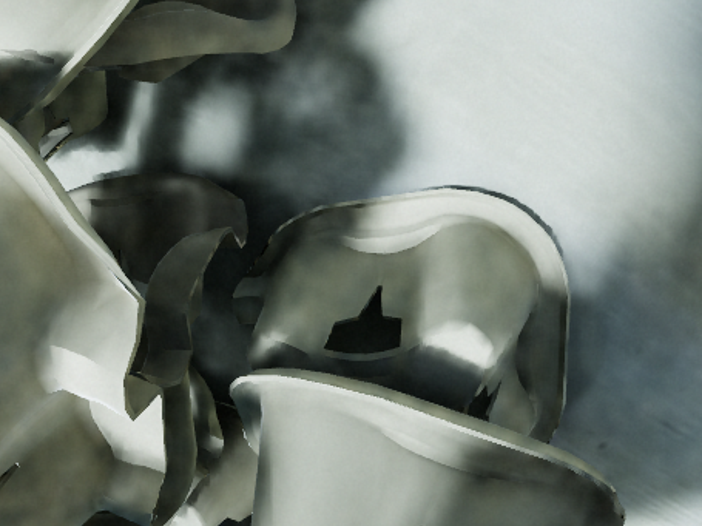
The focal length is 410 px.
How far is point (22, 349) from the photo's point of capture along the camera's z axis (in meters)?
0.040

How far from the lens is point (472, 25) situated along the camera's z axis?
0.104 m

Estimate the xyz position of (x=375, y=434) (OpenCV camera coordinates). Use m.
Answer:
(0.004, 0.034, 0.077)

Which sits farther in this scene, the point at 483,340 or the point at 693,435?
the point at 693,435

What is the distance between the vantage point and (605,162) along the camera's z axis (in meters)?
0.101

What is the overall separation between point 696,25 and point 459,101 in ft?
0.273

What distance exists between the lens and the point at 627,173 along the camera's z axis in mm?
100

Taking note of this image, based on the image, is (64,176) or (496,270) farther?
(64,176)

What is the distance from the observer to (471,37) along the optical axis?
0.344 ft

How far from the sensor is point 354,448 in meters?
0.075

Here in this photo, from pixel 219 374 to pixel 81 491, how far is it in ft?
0.344

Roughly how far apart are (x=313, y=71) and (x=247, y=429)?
11.8cm

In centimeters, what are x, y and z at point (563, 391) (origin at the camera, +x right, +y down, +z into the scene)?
(7.0, 4.2, 11.8)

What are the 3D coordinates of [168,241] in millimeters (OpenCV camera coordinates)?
(-69, -9, 145)

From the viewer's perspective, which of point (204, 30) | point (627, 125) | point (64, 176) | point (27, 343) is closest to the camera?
point (27, 343)

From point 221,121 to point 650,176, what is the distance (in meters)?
0.142

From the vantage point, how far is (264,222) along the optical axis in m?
0.142

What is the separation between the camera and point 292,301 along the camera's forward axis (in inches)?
4.13

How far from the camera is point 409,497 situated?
7.6cm

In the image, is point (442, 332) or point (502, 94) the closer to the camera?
point (442, 332)

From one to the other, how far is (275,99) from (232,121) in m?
0.018

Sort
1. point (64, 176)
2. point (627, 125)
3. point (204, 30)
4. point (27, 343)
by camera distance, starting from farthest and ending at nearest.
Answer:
1. point (64, 176)
2. point (627, 125)
3. point (204, 30)
4. point (27, 343)

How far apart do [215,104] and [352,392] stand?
0.115m
